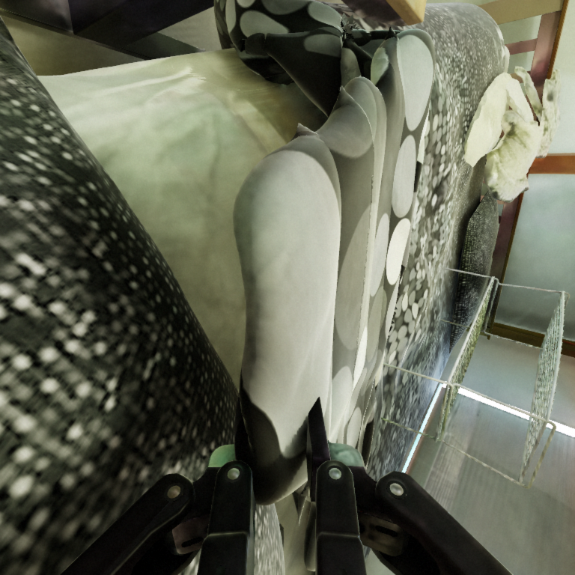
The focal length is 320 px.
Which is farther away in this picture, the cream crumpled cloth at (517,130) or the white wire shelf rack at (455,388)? cream crumpled cloth
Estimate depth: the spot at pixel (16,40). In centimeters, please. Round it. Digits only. 71
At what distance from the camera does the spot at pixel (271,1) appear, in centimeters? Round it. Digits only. 37
